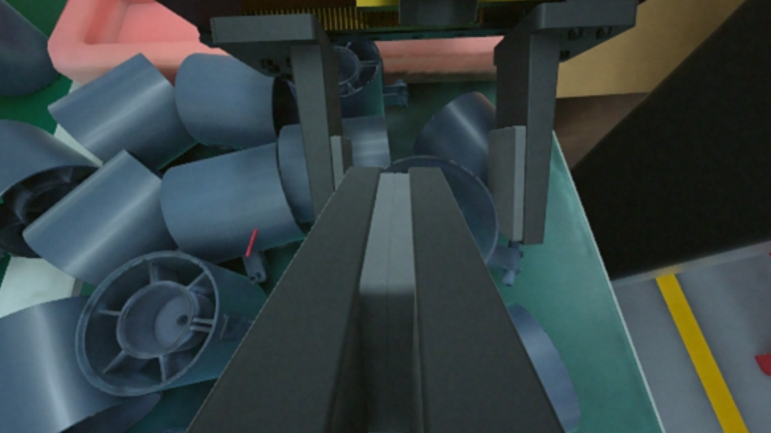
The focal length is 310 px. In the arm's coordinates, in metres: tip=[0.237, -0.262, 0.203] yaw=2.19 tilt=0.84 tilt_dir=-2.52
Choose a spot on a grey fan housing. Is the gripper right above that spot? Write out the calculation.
Grey fan housing: pixel (134, 310)
Spot straight below the gripper: (397, 293)
Gap right in the image ≈ -0.109 m
Gap up in the image ≈ -0.015 m
Image right, in the arm's axes = (cos(yaw), sin(yaw)) = (cos(2.19), sin(2.19)) = (-0.580, 0.814)
Image up, in the arm's axes = (-sin(yaw), cos(yaw)) = (-0.814, -0.580)
Move = gap right * image right + gap up * image up = -0.109 * (-0.580, 0.814) + (-0.015) * (-0.814, -0.580) = (0.075, -0.080) m
New position = tip + move = (0.237, -0.262) + (0.075, -0.080) = (0.312, -0.342) m
Length of the move = sqrt(0.075^2 + (-0.080)^2) = 0.110 m
Lined up (within 0.02 m)? 0.110 >= 0.02, so no
